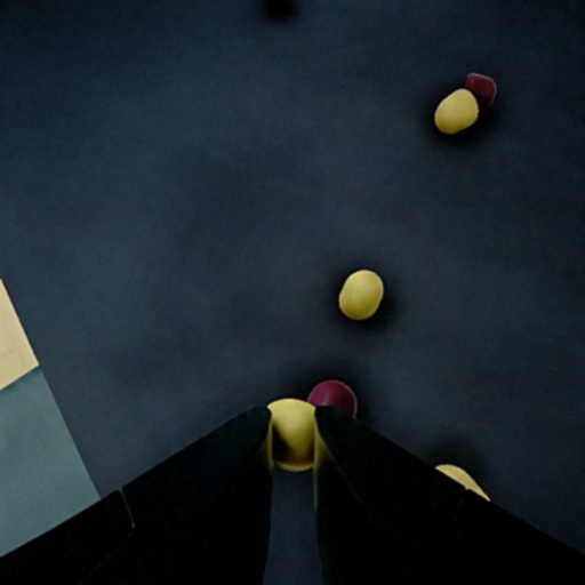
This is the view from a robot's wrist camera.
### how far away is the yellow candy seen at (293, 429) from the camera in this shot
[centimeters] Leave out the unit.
6.0

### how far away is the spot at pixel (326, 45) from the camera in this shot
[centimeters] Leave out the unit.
16.5

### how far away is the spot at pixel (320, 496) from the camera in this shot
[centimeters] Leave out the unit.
5.2

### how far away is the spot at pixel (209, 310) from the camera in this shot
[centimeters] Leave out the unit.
11.3

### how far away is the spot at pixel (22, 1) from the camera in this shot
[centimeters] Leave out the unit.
18.0

